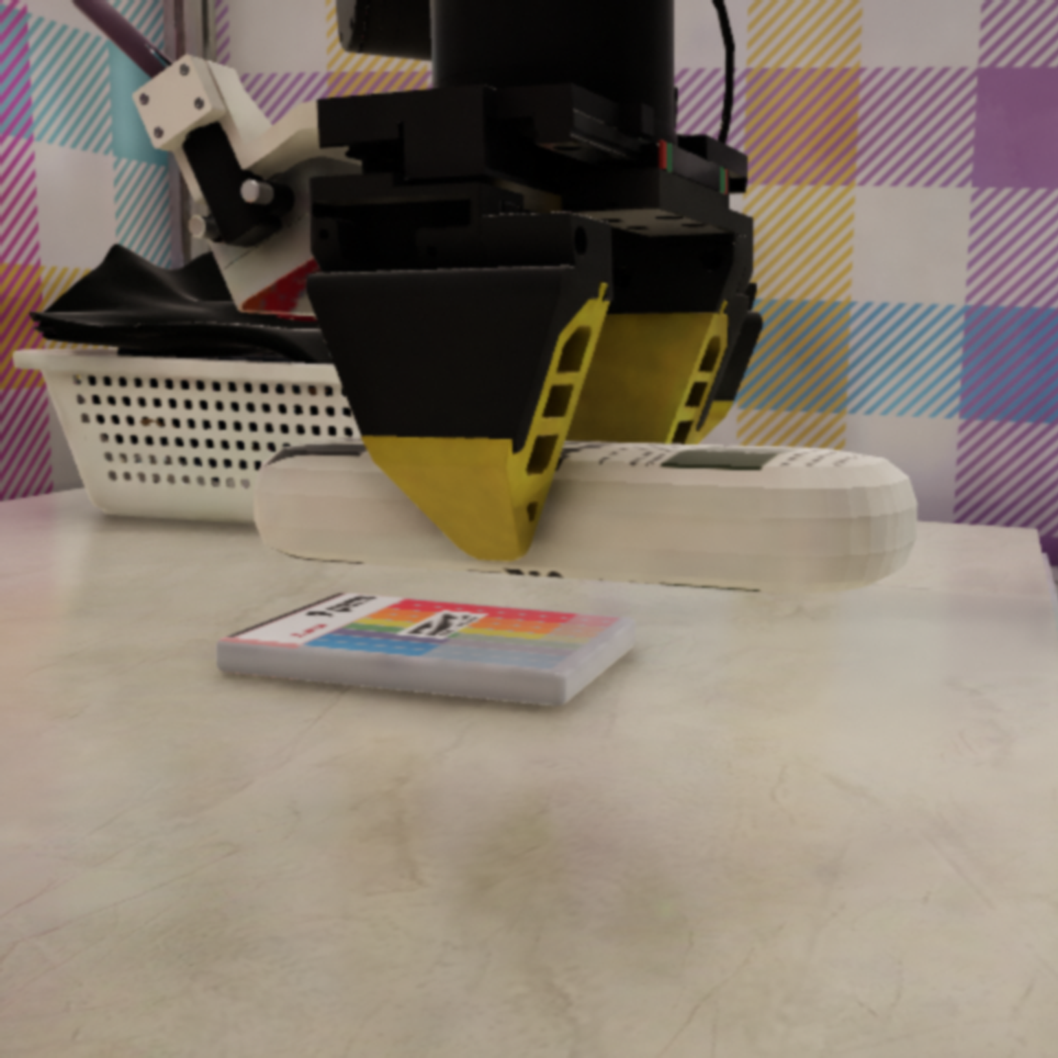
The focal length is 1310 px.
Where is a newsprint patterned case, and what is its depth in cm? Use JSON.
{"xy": [616, 524], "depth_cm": 28.5}
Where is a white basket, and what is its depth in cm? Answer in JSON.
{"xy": [225, 500], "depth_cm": 83.5}
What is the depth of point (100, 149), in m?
1.006
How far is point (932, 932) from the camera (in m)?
0.305
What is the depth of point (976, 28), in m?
0.973
